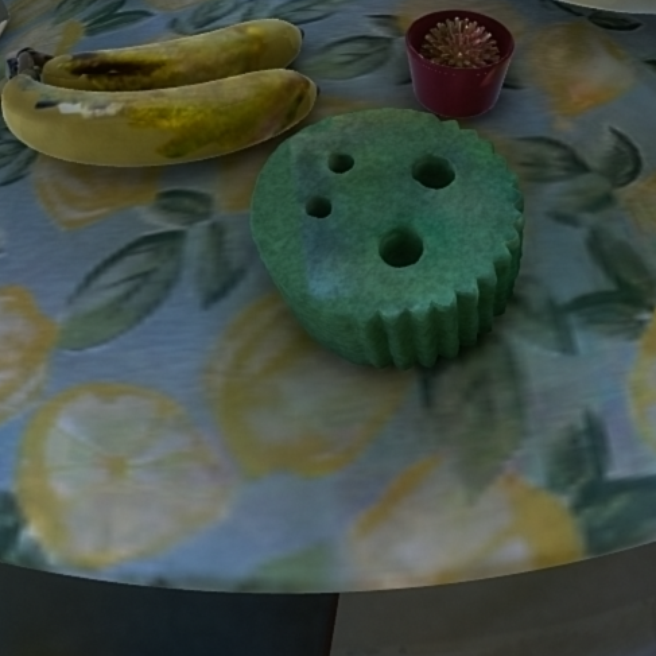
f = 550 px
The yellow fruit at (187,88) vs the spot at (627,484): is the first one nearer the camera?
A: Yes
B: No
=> B
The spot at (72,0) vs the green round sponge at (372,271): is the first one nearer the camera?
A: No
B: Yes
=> A
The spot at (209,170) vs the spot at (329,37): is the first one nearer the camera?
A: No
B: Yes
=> B
